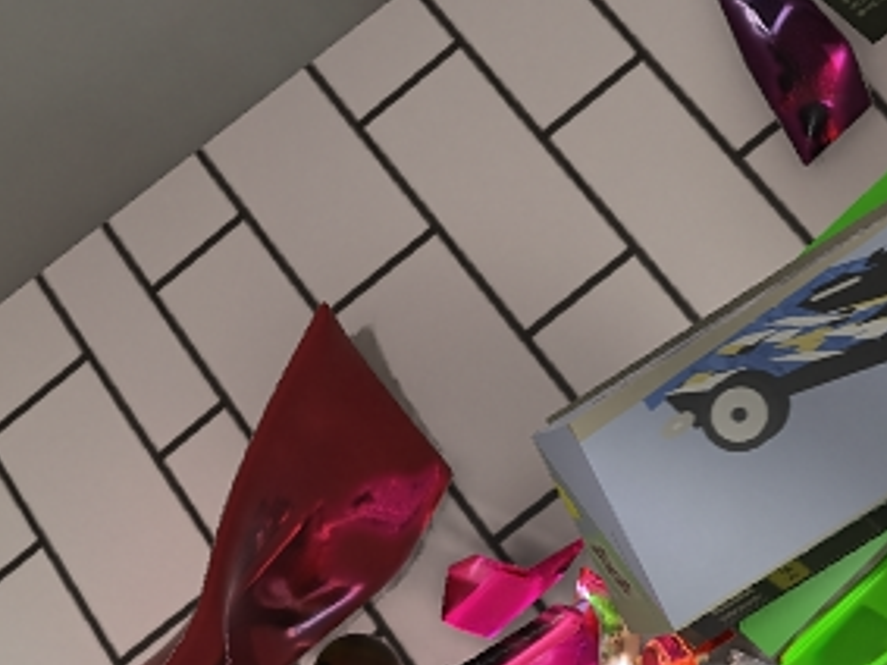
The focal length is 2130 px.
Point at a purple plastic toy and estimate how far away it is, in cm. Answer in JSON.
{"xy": [782, 48], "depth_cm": 108.8}
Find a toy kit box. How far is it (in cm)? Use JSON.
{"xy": [600, 541], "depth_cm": 90.9}
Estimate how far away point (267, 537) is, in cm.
104.0
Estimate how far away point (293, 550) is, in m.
1.061
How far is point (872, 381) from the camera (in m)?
0.865
